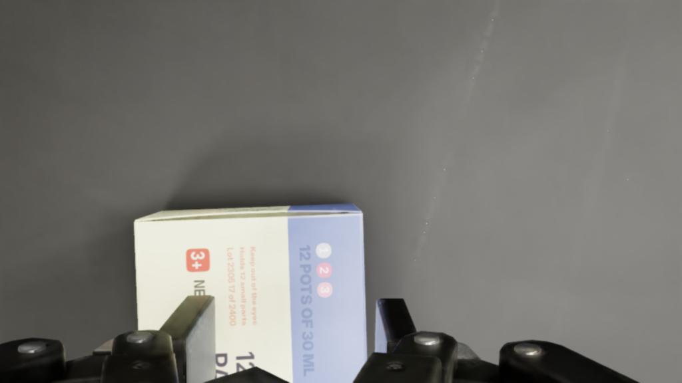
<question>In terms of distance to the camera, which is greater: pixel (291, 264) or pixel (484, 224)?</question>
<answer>Looks like pixel (484, 224).</answer>
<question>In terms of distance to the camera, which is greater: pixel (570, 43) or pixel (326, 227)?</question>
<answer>Looks like pixel (570, 43).</answer>
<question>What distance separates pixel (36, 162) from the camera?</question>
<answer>The camera is 273mm from pixel (36, 162).</answer>
